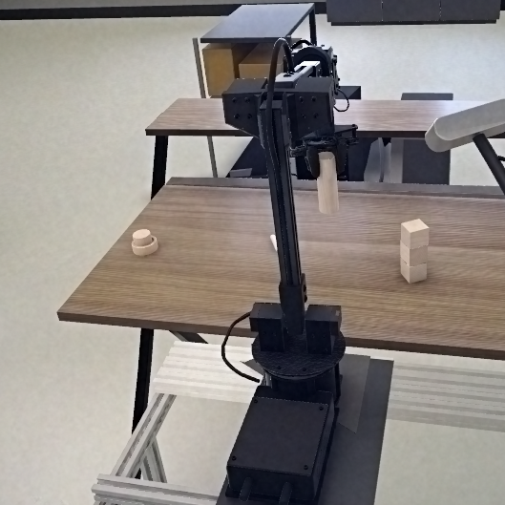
- Test: the wooden cube at pixel x=416, y=238 width greater than 0.7 inches? Reply YES or NO.
= YES.
- how far between the wooden cube at pixel x=416, y=238 and the long cylinder at pixel x=330, y=196
Measure in inches. Leave out the unit.
= 5.5
- Say the depth of the long cylinder at pixel x=330, y=196. Measure in inches. Leave out the unit.
= 38.5
